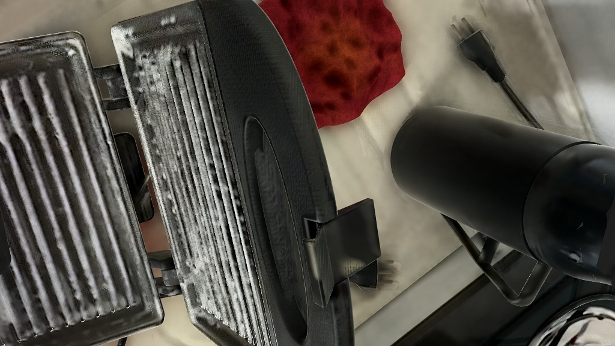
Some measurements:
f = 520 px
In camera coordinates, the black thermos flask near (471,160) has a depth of 14.5 inches.
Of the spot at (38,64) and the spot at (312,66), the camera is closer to the spot at (38,64).
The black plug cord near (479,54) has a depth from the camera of 17.6 inches.
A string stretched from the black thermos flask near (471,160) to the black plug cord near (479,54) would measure 5.0 inches.
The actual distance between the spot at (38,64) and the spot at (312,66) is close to 7.8 inches.
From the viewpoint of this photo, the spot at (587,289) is 18.8 inches away.
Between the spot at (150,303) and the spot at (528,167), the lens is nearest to the spot at (528,167).
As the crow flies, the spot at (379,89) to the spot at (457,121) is 2.8 inches.
